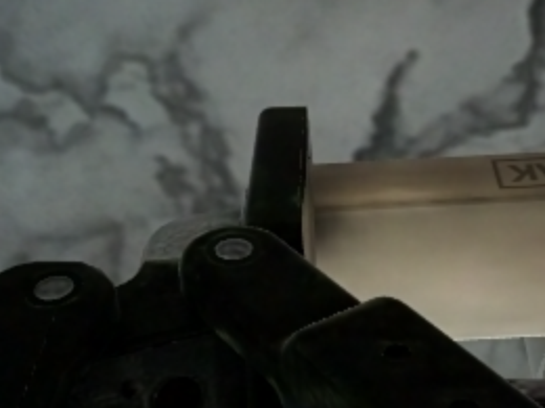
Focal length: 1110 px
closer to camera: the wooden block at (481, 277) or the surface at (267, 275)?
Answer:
The surface at (267, 275)
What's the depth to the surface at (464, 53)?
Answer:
9.5in
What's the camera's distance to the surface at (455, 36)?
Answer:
9.5in
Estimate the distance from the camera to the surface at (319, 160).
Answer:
10.1in
